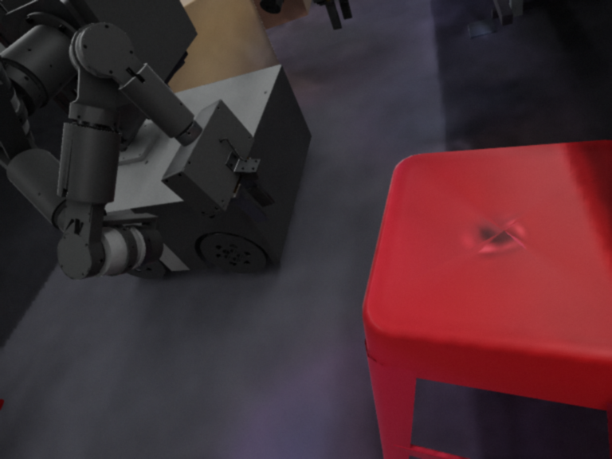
From where the picture was taken, the point at (52, 384) is about 1.116 metres away.
The point at (266, 341) is at a depth of 0.961 metres.
The point at (147, 68) appears at a camera distance of 0.483 metres.
From the look of it, the point at (244, 300) is 1.067 metres from the camera.
The scene depth at the point at (119, 198) is 0.997 metres.
The point at (245, 76) lies at roughly 1.210 metres from the camera.
The distance from the camera to the point at (385, 36) is 1.755 metres.
